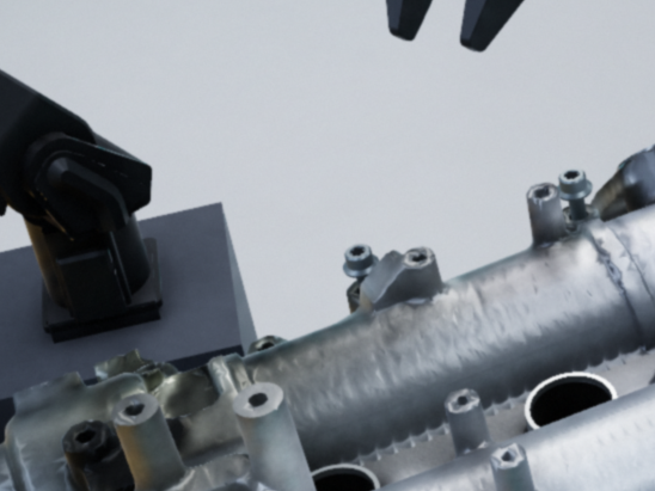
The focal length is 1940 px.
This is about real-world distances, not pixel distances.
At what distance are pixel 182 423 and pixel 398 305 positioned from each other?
8.8cm

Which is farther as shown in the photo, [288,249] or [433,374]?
[288,249]

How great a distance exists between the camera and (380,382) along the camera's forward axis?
25.28 inches

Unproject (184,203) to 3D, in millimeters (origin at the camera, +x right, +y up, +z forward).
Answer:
(-188, 55, 2563)

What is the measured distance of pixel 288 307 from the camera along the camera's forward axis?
2.328 m

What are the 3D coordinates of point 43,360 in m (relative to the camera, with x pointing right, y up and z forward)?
(-0.150, -0.061, 1.027)

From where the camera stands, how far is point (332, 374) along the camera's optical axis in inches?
25.36

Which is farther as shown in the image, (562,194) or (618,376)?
(562,194)

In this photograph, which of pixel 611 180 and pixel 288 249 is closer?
pixel 611 180

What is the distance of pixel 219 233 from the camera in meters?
1.095

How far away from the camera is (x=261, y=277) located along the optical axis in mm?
2390

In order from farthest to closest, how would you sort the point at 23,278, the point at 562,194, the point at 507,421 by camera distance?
the point at 23,278 → the point at 562,194 → the point at 507,421

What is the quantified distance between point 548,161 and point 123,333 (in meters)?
1.507

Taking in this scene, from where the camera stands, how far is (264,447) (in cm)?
55.8

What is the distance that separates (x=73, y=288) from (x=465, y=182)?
150.0 centimetres

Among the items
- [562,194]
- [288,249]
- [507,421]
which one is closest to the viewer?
[507,421]

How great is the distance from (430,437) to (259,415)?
0.107m

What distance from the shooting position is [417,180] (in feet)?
8.207

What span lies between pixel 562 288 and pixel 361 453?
0.288ft

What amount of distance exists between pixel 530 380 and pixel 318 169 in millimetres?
1929

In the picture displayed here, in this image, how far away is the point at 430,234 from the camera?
7.863 ft

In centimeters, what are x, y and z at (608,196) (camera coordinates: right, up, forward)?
(10.4, 1.8, 71.5)

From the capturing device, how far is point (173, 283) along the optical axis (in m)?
1.063
